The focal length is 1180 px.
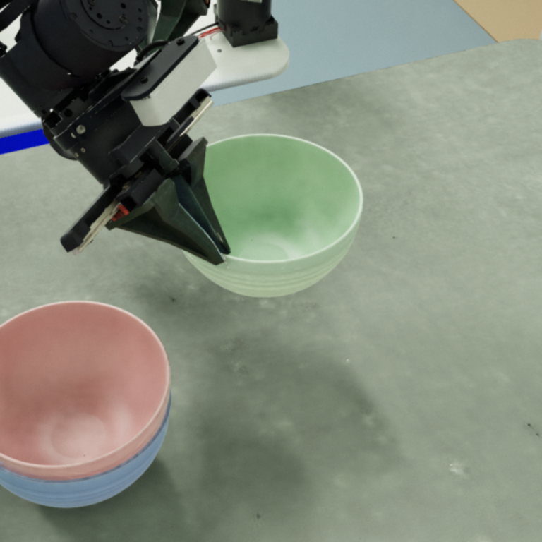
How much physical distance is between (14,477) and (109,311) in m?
0.146

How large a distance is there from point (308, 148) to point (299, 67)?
5.732ft

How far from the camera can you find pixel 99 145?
776mm

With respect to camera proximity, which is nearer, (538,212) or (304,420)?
(304,420)

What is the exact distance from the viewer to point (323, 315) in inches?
39.86

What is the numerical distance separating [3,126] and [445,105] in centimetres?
45.9

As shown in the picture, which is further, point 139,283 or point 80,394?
point 139,283

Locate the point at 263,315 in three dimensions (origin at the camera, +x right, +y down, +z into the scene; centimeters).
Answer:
(-0.6, 3.8, 101.1)

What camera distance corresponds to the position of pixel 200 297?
3.362ft

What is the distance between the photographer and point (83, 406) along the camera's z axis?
2.932 feet

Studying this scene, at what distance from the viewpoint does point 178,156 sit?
2.680 feet

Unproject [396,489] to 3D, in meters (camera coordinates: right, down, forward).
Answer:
(0.094, 0.163, 0.880)

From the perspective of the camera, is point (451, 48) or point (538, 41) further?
point (451, 48)

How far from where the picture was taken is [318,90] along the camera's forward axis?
1259mm

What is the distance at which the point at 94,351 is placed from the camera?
0.897 m

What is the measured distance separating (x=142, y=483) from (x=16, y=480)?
0.114 meters

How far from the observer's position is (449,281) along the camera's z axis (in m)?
1.047
